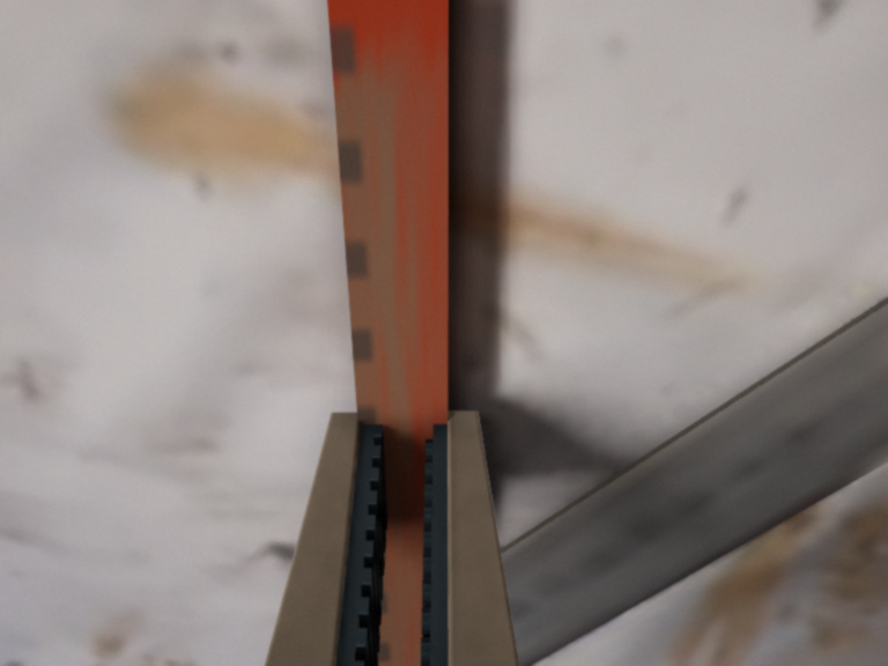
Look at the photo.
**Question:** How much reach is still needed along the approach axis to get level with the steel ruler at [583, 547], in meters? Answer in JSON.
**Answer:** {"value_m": 0.008}

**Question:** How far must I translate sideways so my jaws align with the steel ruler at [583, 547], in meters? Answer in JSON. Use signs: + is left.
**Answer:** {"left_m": -0.028}

